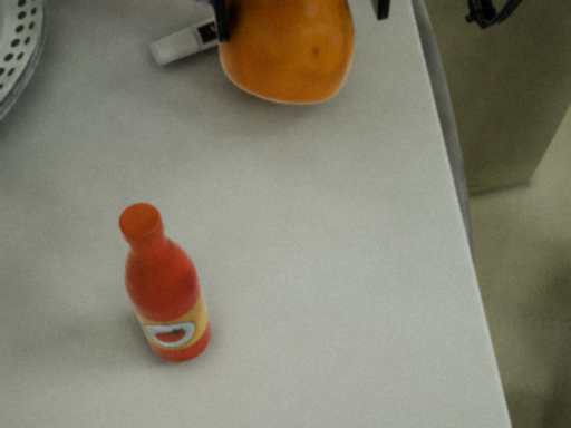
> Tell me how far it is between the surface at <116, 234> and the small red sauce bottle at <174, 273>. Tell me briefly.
Roughly 11.5 cm.
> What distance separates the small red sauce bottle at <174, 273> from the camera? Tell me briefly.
Close to 30.0 cm.
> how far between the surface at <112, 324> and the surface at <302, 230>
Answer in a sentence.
I get 11.4 cm.
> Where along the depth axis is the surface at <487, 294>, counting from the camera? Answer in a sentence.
It's about 132.5 cm away.
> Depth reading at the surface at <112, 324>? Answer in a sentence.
The surface at <112, 324> sits about 37.4 cm away.
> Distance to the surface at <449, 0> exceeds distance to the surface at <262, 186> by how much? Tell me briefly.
Just about 55.5 cm.
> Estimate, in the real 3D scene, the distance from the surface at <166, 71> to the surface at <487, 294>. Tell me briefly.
Somewhere around 99.3 cm.
